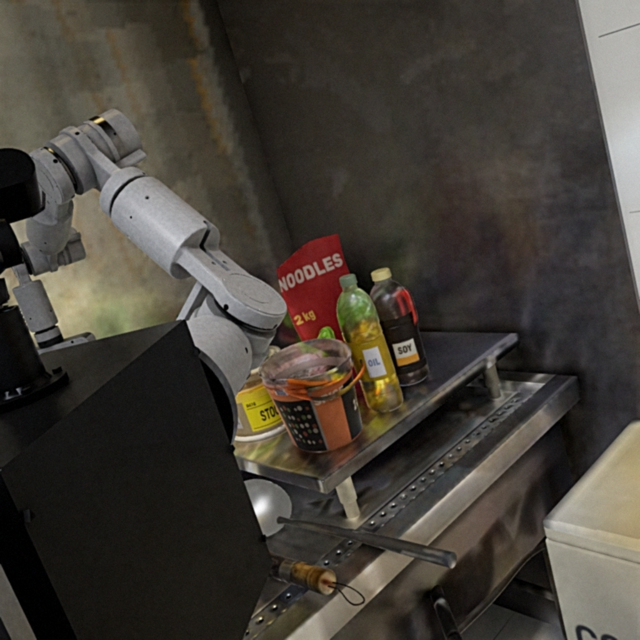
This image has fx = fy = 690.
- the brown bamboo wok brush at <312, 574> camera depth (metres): 1.0
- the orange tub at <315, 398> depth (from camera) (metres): 1.2
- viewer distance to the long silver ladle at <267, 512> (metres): 1.3
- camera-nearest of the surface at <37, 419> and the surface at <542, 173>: surface at <37, 419>
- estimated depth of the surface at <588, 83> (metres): 1.2
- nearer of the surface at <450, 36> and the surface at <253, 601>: surface at <253, 601>
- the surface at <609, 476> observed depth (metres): 1.3
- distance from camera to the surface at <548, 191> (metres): 1.4
